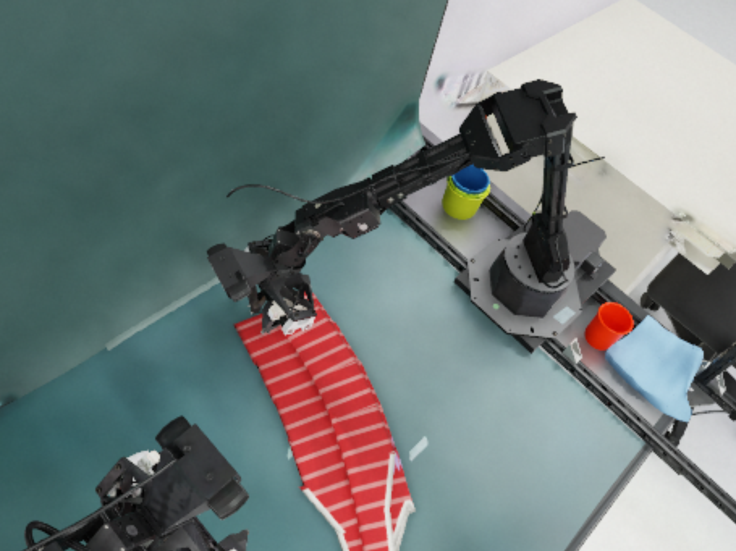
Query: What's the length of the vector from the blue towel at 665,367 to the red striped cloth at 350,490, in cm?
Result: 58.3 cm
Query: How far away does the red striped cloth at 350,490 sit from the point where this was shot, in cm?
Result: 90.5 cm
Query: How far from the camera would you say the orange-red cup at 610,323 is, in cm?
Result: 112.4 cm
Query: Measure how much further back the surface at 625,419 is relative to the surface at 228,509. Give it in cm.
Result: 52.0 cm
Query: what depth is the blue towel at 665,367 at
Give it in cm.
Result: 108.7 cm
